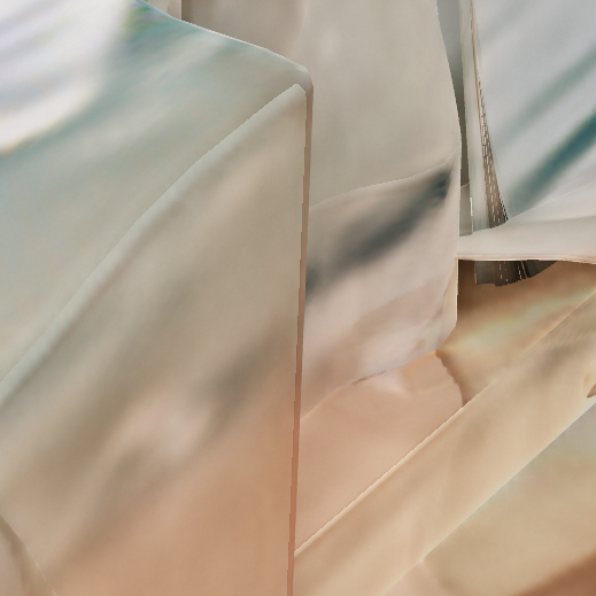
I want the one farther from the camera, pixel (94, 18) or pixel (469, 270). Tell me briefly.
Answer: Pixel (469, 270), I'd say.
What's the range from the camera to pixel (384, 575)? In centimetres, please. Tell me briefly.
Answer: 69 centimeters from the camera.
Which of pixel (482, 288) and pixel (284, 176) is at the greater distance from the camera? Tell me briefly.
Answer: Looks like pixel (482, 288).
Distance of pixel (173, 227) from the lens? In centimetres, please. Tell me briefly.
Answer: 58 centimeters, roughly.
the depth at pixel (121, 423)? In centimetres, please. Tell me briefly.
Answer: Roughly 59 centimeters.
Taking depth into account, what's the distance between pixel (121, 423) and pixel (284, 176)? In centimetres, please. Tell me briefly.
Answer: About 5 centimeters apart.
